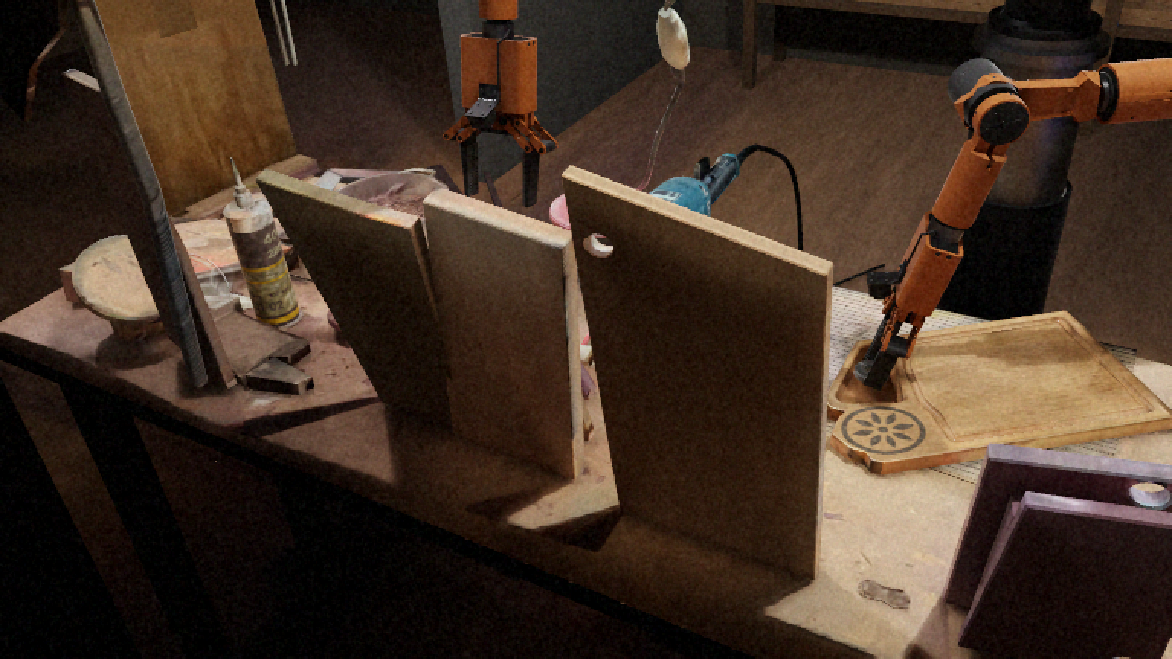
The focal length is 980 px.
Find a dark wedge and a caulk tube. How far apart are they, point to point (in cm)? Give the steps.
Dark wedge: pixel (267, 380), depth ≈ 125.2 cm
Caulk tube: pixel (264, 263), depth ≈ 132.2 cm
Gap in the image plane ≈ 15.7 cm
Depth gap = 132.2 - 125.2 = 7.0 cm
Total distance = √(gap in the image plane² + depth gap²) = √(15.7² + 7.0²) = 17.2 cm
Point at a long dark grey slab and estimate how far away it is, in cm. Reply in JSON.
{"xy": [186, 328], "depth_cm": 118.6}
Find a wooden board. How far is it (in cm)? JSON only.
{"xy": [531, 421], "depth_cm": 104.9}
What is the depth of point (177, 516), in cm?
234.5
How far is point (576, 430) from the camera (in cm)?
103.3
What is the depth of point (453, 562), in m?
2.169
